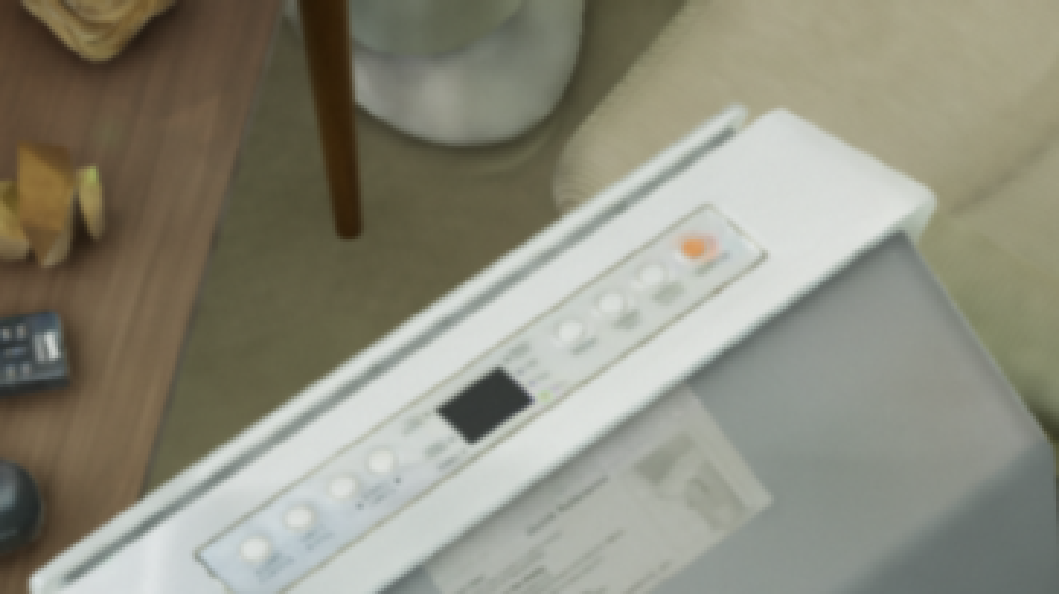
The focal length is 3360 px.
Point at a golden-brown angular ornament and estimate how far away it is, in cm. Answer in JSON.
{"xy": [4, 205], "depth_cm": 188.6}
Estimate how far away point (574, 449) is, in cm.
160.2
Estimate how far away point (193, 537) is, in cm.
158.6
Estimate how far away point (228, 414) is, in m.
2.555
